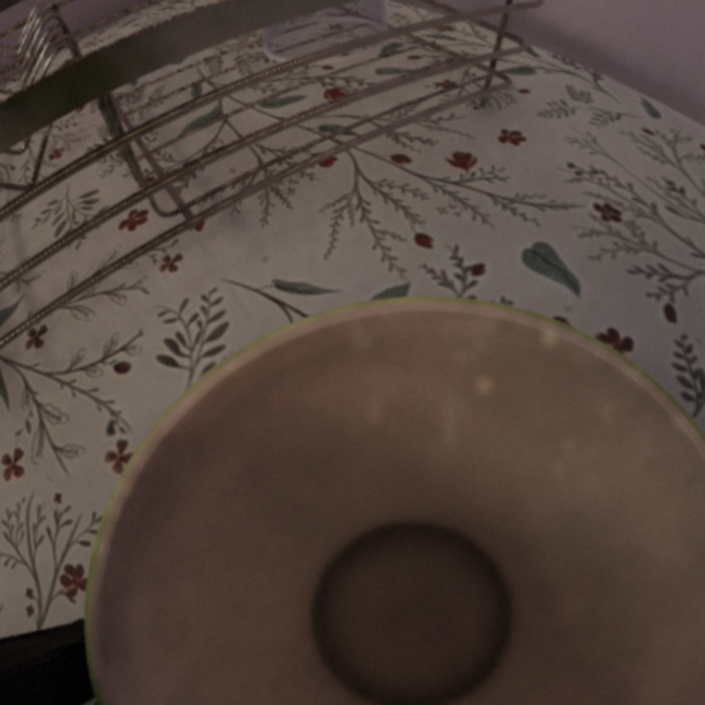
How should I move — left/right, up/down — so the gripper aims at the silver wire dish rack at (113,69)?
83 millimeters to the left, 121 millimeters up.
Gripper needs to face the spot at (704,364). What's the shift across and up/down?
125 millimeters to the right, 28 millimeters up.
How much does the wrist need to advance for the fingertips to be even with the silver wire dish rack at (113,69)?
About 50 millimeters.
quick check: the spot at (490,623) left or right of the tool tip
Right.
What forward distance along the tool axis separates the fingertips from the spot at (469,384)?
About 16 millimeters.
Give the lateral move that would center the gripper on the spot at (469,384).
7 millimeters to the right.
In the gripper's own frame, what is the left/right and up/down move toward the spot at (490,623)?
22 millimeters to the right, 35 millimeters down.
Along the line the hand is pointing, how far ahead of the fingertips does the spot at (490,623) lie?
About 49 millimeters.
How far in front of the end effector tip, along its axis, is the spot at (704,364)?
About 112 millimeters.
